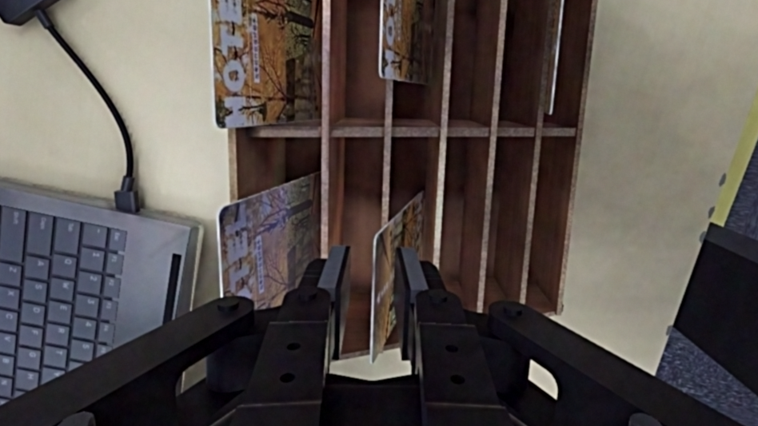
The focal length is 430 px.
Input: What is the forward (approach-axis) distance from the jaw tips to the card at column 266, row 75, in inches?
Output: 0.8 inches.
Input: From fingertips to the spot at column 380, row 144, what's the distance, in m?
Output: 0.092 meters.
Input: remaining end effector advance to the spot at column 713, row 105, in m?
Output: 0.144 meters.
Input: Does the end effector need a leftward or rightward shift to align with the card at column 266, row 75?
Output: Left.
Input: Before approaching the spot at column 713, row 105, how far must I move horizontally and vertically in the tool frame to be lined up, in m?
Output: 0.234 meters to the right / 0.057 meters up.
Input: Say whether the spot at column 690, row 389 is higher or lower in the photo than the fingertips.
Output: Lower.
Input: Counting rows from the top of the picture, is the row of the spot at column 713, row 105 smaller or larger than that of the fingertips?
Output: Smaller.
